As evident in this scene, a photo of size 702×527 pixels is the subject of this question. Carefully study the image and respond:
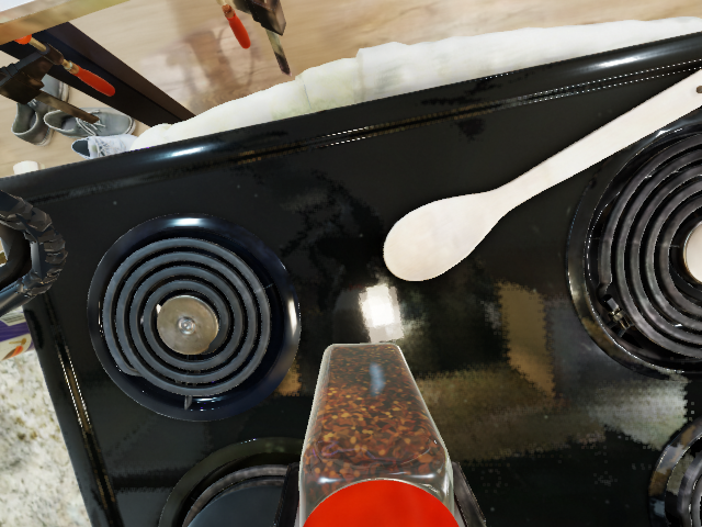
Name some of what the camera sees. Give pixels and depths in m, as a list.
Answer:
- spice jar (364,382): 0.153 m
- stove burner coil (689,257): 0.237 m
- wooden spoon (444,224): 0.240 m

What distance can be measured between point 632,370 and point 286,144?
36.0 centimetres

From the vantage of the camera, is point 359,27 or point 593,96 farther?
point 359,27

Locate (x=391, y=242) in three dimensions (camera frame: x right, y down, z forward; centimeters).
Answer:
(3.3, -1.8, 23.9)

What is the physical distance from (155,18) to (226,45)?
0.928ft

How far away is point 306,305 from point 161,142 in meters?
0.231

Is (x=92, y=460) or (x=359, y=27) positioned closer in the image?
(x=92, y=460)

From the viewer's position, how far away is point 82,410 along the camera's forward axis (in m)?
0.264

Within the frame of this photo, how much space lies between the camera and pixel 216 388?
0.251 metres

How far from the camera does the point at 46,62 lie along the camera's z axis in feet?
1.353

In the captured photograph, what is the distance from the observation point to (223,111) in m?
0.293

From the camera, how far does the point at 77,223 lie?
9.80 inches

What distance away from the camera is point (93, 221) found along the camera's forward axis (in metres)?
0.249

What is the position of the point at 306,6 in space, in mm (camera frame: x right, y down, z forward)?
(-166, -963, 1081)

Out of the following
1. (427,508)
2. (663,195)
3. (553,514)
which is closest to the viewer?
(427,508)

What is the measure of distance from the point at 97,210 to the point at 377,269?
0.809 feet

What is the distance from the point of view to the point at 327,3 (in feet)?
3.542

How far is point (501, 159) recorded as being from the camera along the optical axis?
0.790ft
